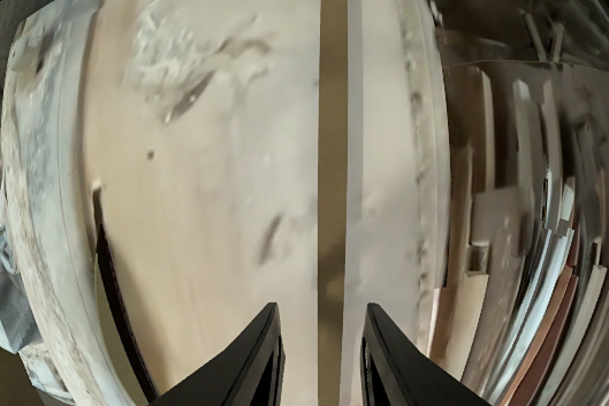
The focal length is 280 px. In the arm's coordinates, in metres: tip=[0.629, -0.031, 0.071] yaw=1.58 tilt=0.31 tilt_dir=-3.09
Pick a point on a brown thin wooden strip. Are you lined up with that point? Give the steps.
Brown thin wooden strip: at (327, 168)
Spot straight below the gripper: (321, 300)
Gap right in the picture ~ 0.002 m
Gap up in the picture ~ 0.053 m
Picture right, in the arm's axes = (cos(yaw), sin(yaw)) = (cos(1.58), sin(1.58)) = (-0.009, 1.000)
Picture up, in the arm's axes = (-sin(yaw), cos(yaw)) = (-1.000, -0.009)
Move = gap right * picture right + gap up * picture up = 0.002 * (-0.009, 1.000) + 0.053 * (-1.000, -0.009) = (-0.053, 0.002) m
New position = tip + move = (0.629, -0.031) + (-0.053, 0.002) = (0.576, -0.029) m
Distance to move = sqrt((-0.053)**2 + 0.002**2) = 0.053 m
Lined up (within 0.02 m)? 0.053 >= 0.02, so no
